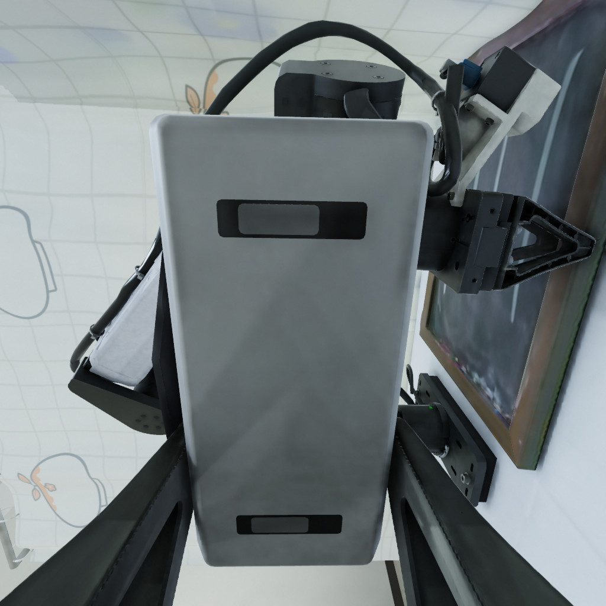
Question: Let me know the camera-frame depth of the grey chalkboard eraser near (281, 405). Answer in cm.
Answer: 7.5 centimeters.

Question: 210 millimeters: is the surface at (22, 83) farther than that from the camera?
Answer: Yes.

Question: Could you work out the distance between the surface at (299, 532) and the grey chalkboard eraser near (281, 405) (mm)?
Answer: 39 millimeters.

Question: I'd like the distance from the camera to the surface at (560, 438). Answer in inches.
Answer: 11.6 inches.

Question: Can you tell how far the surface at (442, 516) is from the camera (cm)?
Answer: 6.5 centimeters.

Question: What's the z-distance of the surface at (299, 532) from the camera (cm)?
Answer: 8.8 centimeters.

